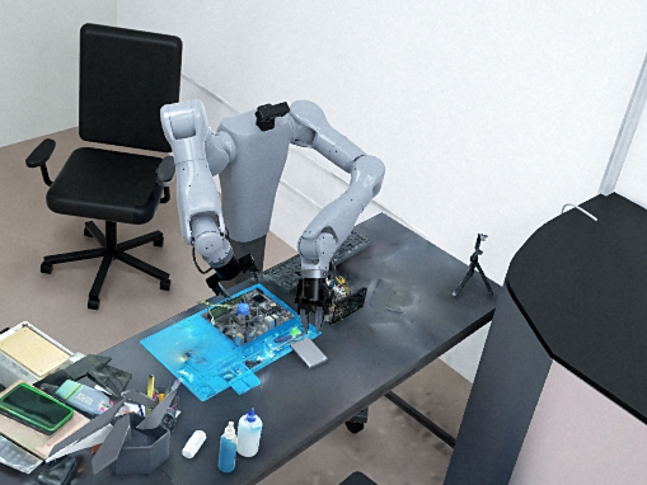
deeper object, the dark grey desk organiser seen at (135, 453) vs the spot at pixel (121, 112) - the spot at pixel (121, 112)
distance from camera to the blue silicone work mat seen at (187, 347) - 2.65m
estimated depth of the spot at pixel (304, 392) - 2.56m
